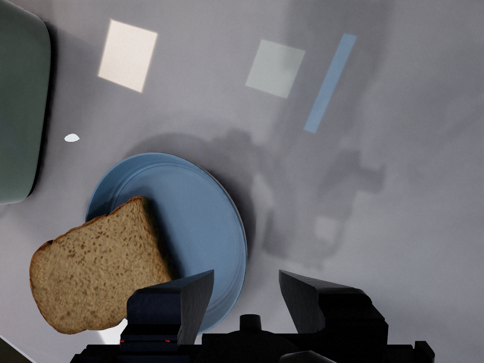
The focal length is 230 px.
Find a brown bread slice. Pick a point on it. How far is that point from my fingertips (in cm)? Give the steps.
Where the fingertips would meet: pixel (246, 272), depth ≈ 20.0 cm
Brown bread slice: pixel (82, 270), depth ≈ 25.8 cm
Ahead = object depth − fingertip depth = 25.8 − 20.0 = 5.8 cm
Right of the fingertips ≈ -18.5 cm
Down from the fingertips ≈ 2.0 cm
Distance = √(ahead² + right² + down²) = √(5.8² + (-18.5)² + 2.0²) = 19.5 cm
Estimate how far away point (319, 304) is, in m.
0.122
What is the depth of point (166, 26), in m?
0.266
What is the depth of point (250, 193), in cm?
25.2
